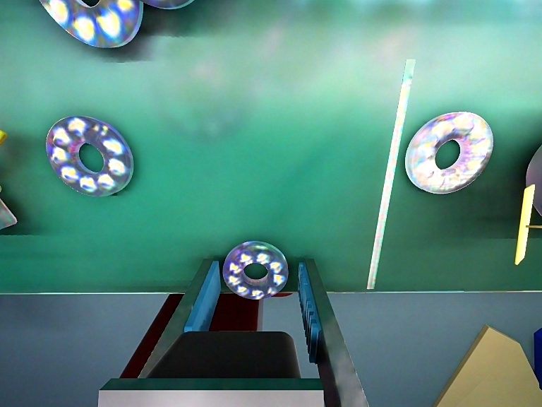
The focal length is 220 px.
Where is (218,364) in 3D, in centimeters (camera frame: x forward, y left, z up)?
(3.3, 0.8, -2.5)

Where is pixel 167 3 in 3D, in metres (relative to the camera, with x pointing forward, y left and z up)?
(0.079, 0.038, 0.073)

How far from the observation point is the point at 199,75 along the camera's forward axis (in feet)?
0.339

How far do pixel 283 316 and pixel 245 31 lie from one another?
4.248ft

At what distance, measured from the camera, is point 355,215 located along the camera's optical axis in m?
0.127

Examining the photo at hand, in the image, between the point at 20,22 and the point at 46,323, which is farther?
the point at 46,323

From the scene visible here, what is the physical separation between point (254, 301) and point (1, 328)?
1833 mm

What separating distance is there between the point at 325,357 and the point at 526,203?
0.348ft

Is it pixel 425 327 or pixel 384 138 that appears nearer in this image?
pixel 384 138

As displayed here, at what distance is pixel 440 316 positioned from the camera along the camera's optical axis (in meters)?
1.185

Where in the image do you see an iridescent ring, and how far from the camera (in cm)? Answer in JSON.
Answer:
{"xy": [241, 283], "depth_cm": 13.7}

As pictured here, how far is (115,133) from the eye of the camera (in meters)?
0.109

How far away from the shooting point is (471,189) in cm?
12.2

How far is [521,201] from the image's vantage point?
4.90 inches

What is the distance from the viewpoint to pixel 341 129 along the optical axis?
11.1cm

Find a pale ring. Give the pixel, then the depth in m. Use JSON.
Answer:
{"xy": [418, 158], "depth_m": 0.110}

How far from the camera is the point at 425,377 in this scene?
135.1cm

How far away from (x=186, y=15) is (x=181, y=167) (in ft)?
0.223
